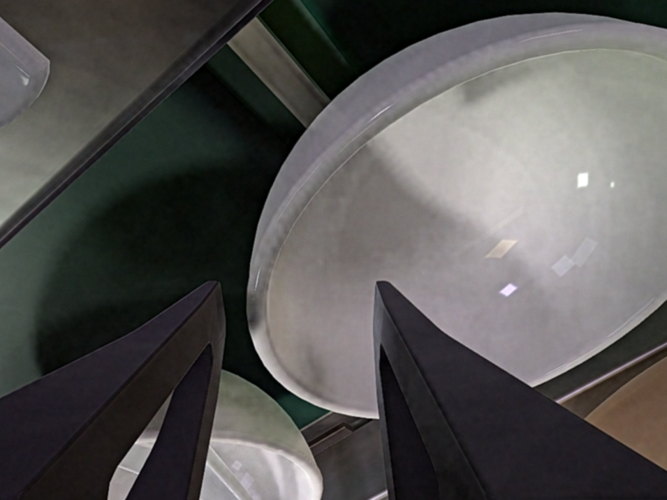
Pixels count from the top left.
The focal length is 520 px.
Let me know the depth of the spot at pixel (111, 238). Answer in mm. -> Around 149 millimetres
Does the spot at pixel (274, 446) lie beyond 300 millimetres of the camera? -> No
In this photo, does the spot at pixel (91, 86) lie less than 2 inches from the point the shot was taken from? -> No
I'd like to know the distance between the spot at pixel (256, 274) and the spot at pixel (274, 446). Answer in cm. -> Around 7.0 centimetres
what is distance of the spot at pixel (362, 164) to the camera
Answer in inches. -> Around 5.5 inches
